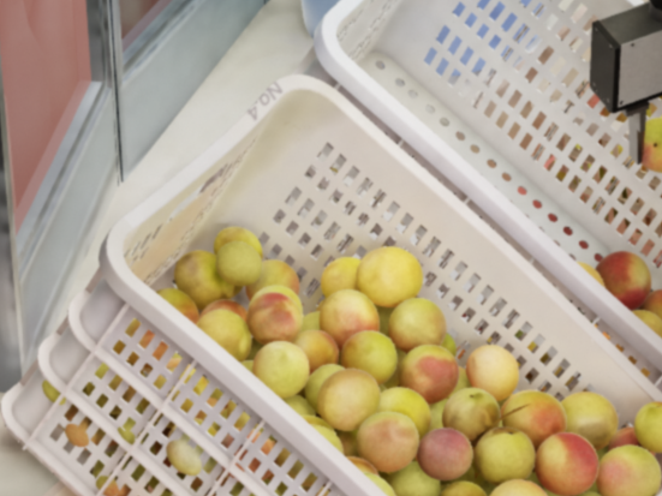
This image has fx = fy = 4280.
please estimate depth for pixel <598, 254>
4.4 m

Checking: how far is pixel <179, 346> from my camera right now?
3.8 m

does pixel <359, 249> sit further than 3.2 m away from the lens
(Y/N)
Y

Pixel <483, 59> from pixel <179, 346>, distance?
0.7 m

